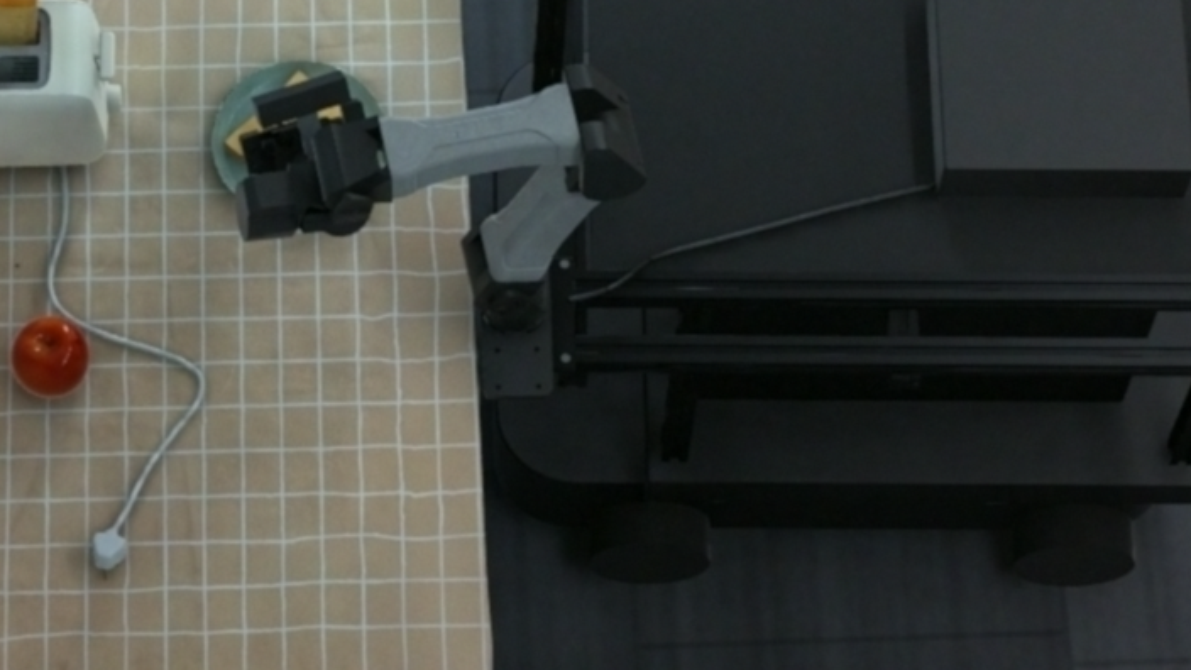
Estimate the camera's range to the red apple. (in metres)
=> 4.36 m
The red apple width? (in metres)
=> 0.08 m
